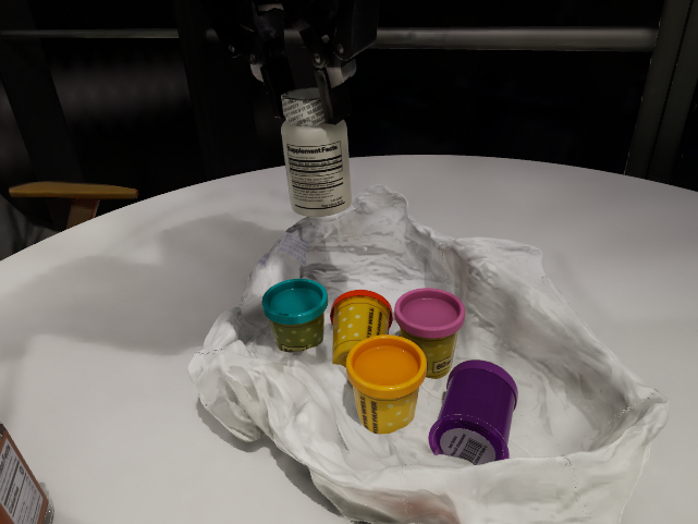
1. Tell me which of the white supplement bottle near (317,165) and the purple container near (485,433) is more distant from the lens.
the white supplement bottle
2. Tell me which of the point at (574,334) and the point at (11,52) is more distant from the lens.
the point at (11,52)
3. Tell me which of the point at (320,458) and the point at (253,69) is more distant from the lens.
the point at (253,69)
